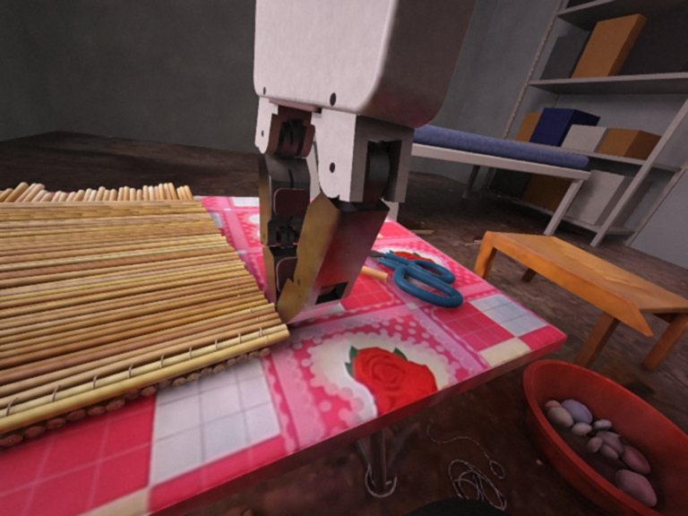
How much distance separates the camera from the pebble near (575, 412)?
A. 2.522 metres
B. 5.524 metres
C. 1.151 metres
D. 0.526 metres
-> D. 0.526 metres
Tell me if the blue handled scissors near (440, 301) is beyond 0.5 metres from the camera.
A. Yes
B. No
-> B. No
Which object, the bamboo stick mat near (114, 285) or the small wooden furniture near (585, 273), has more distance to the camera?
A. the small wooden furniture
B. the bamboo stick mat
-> A. the small wooden furniture
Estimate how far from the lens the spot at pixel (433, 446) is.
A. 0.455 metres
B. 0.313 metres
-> A. 0.455 metres
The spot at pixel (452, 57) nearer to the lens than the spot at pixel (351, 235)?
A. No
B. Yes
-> B. Yes
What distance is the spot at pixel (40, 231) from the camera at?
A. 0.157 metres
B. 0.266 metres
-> B. 0.266 metres
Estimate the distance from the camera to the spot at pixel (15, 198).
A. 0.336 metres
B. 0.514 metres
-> A. 0.336 metres
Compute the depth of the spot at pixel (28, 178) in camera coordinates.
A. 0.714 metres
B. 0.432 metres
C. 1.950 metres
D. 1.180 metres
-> D. 1.180 metres
